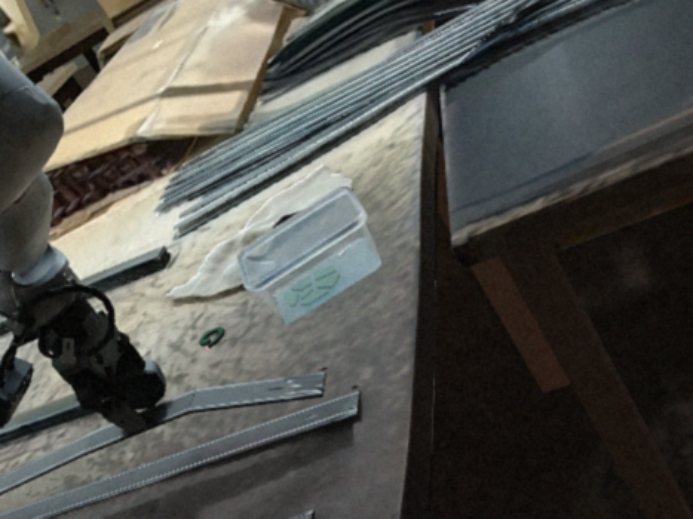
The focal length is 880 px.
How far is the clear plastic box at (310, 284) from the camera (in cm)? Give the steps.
Physical size: about 14.7 cm
Edge pixels: (272, 309), (375, 243)
Apparent size = sqrt((375 - 272)^2 + (309 - 243)^2) = 122 px
Depth = focal length * physical size / apparent size = 880 * 14.7 / 122 = 106.0 cm
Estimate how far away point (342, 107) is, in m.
1.580
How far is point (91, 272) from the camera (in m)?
1.642
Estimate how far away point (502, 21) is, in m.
1.474
